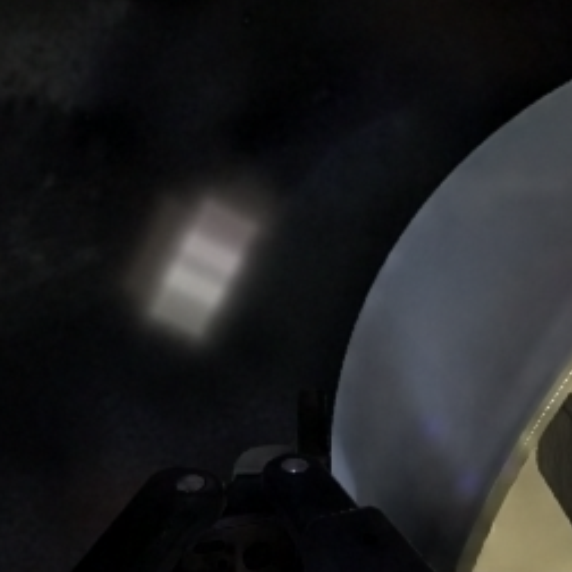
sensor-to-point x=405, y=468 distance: 4.9 inches
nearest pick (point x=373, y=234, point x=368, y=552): point x=368, y=552
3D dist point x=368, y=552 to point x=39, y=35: 5.8 inches
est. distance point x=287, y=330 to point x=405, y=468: 3.3 inches
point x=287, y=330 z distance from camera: 7.9 inches
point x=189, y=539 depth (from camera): 4.2 inches
